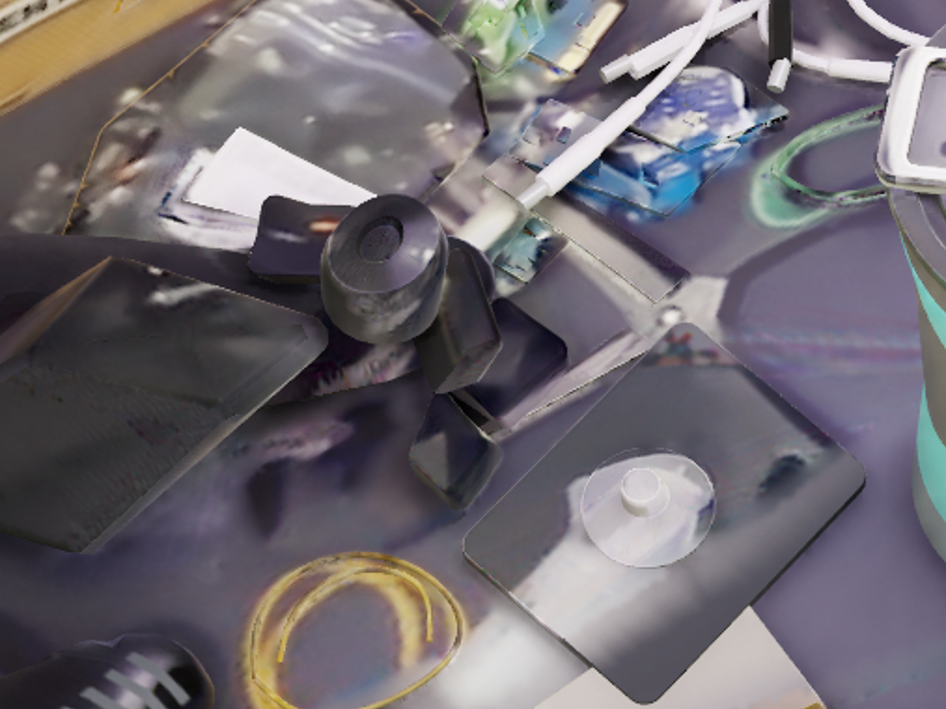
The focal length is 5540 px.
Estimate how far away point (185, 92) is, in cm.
143.7
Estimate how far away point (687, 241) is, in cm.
141.9
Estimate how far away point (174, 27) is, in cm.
145.3
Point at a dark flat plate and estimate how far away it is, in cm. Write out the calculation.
Position in the image: (637, 650)
Edges: (547, 632), (781, 395)
Span in the image = √((781 - 547)² + (632 - 395)²) = 333 px
Actual span ≈ 8.5 cm
Depth = focal length · actual span / span in the image = 5540 · 8.5 / 333 = 141.4 cm
